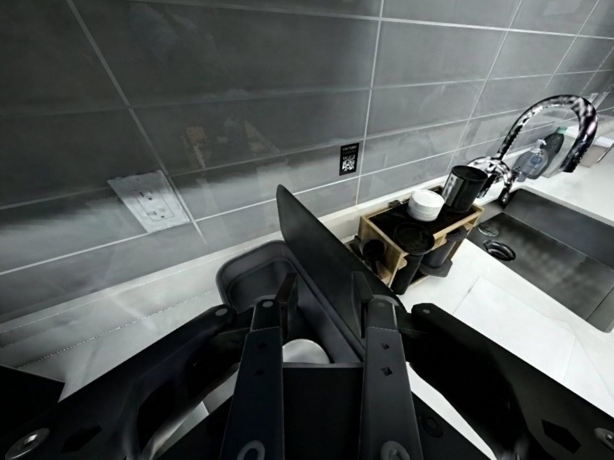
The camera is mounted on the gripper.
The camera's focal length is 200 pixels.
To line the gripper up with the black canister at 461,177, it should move 10 in to the right and 4 in up.
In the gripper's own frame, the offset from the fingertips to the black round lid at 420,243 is 7 in to the right, 1 in down and 9 in forward.
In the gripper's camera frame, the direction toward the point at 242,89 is up.
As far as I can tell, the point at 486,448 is 12 in from the camera.
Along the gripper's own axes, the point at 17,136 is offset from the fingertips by 14 in to the left, 5 in up and 4 in forward.
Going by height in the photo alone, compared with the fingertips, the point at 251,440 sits lower.
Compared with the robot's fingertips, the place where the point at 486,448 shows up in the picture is lower.
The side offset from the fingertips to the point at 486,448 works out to 10 in to the right.
